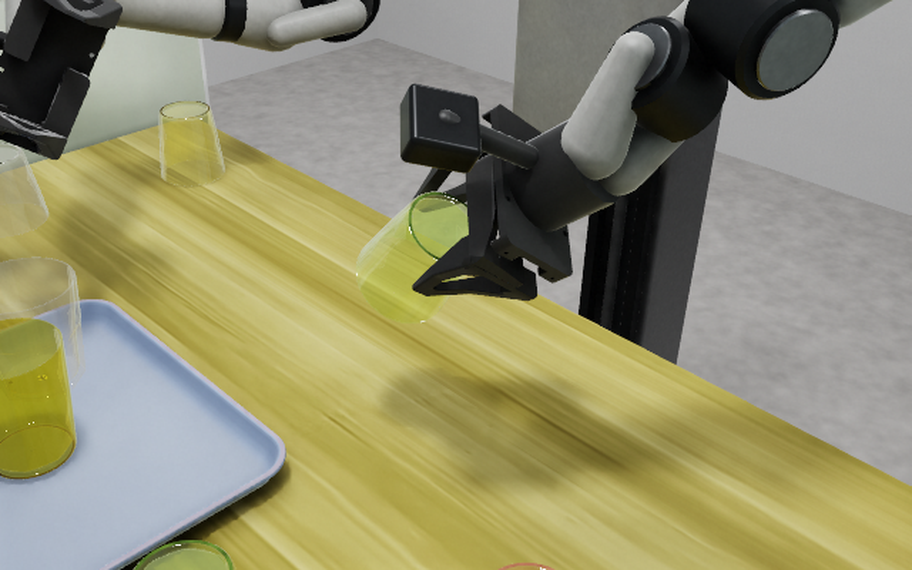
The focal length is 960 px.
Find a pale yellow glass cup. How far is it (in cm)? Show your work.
Pixel: (195, 144)
Opposite edges: (192, 101), (192, 184)
Span in pixels = 184 - 101 = 83 px
True span: about 9.6 cm
Distance = focal length * true span / span in pixels = 960 * 9.6 / 83 = 111.0 cm
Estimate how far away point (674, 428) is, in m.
0.739
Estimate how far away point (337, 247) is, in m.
0.966
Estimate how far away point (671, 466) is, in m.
0.702
